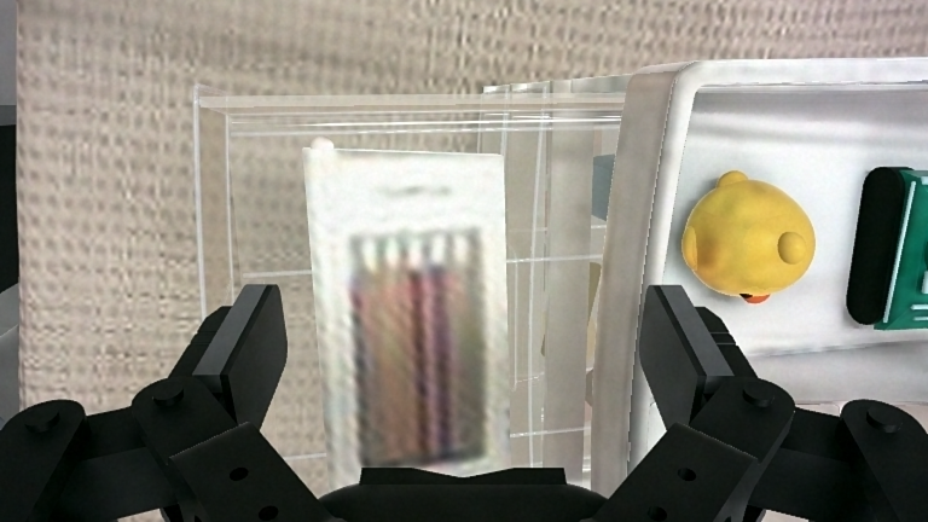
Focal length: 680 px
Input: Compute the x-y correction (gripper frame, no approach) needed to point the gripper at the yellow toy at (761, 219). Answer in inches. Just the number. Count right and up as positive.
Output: 3.1, 0.5
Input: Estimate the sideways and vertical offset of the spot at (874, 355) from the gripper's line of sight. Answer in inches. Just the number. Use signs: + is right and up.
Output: 5.2, -1.6
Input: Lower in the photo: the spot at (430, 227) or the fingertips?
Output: the fingertips
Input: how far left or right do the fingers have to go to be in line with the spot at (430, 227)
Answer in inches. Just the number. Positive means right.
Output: -0.5
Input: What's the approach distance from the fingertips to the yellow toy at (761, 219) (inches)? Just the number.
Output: 0.8
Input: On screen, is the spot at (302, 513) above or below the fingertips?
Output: below
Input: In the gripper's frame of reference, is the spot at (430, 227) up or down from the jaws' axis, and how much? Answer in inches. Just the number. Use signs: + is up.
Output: -0.6
